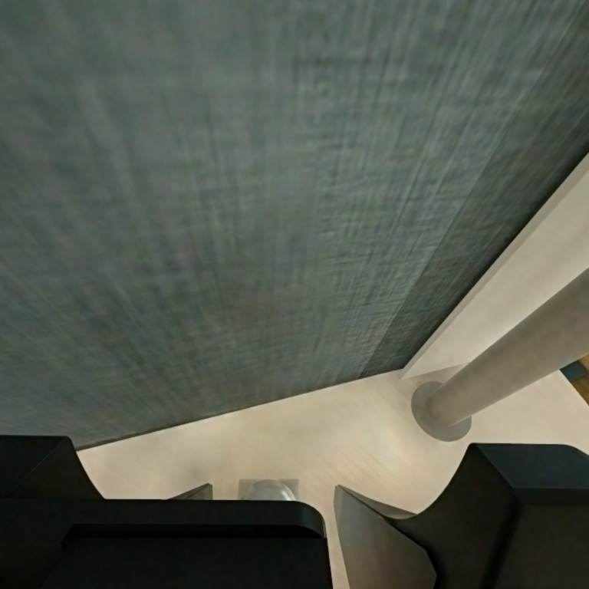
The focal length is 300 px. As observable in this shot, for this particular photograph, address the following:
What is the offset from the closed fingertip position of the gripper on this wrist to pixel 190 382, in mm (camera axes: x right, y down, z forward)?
(-44, -47, 15)

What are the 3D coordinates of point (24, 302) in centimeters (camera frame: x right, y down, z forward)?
(-7.8, 0.2, 8.7)

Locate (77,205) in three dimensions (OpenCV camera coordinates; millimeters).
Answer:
(-49, -20, 68)

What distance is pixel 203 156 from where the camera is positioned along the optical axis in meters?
0.067

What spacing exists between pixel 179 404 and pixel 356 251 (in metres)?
0.139

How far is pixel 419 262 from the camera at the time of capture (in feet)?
0.397

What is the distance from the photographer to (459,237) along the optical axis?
0.374 feet

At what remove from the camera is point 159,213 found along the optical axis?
0.075 meters

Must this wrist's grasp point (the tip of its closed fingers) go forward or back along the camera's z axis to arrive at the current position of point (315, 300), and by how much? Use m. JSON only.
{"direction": "back", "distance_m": 0.018}

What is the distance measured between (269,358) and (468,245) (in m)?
0.105

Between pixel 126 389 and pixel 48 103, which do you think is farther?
pixel 126 389

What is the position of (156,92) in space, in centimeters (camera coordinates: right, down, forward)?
(-2.5, -3.7, 5.5)

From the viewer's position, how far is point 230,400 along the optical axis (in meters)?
0.193

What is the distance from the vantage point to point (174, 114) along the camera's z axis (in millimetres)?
59

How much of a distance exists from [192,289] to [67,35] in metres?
0.066

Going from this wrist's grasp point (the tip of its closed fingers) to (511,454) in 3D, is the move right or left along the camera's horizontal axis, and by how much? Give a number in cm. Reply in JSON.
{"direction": "right", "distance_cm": 4.4}

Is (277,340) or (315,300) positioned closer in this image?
(315,300)

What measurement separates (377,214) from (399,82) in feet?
0.118

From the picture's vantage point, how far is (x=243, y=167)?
7.1cm

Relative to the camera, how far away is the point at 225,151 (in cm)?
6.7

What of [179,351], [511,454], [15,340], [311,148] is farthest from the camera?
[179,351]

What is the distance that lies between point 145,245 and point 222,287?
0.029 metres

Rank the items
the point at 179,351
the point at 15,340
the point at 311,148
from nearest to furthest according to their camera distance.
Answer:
the point at 311,148 < the point at 15,340 < the point at 179,351

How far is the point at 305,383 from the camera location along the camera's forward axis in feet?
0.667

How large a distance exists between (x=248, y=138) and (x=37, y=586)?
0.079 meters

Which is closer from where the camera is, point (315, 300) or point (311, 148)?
point (311, 148)

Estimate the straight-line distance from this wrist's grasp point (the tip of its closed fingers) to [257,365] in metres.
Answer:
0.059
